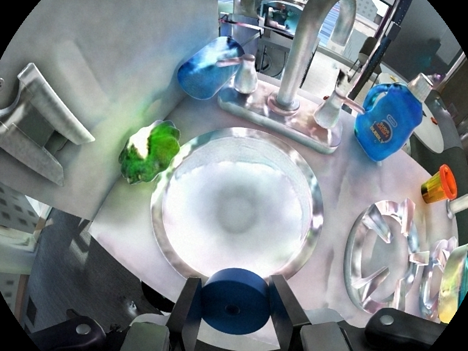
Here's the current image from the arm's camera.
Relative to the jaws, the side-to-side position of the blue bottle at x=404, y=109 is 17.0 cm to the right.
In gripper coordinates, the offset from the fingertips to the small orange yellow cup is 29.1 cm to the right, 3.1 cm up and 6.8 cm forward.
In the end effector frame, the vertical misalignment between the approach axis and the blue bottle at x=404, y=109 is 12.3 cm up.
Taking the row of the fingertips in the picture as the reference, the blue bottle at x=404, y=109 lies above it.
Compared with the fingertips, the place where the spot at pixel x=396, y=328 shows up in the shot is lower.
